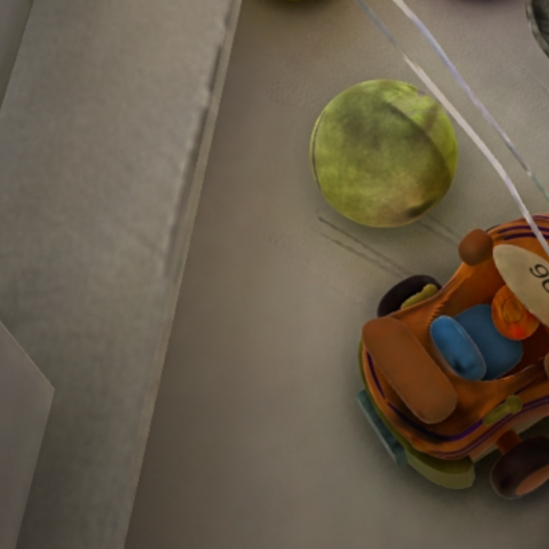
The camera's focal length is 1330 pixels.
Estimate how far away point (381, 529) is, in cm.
52.8
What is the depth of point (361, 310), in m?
0.575
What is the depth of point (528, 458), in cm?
50.7
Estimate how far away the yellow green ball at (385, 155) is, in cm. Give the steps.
True span ≈ 6.3 cm
Edges: (331, 100), (435, 205)
Span in pixels = √((435 − 331)² + (205 − 100)²) = 148 px
Distance from the camera = focal length × true span ÷ span in pixels = 1330 × 6.3 ÷ 148 = 56.6 cm
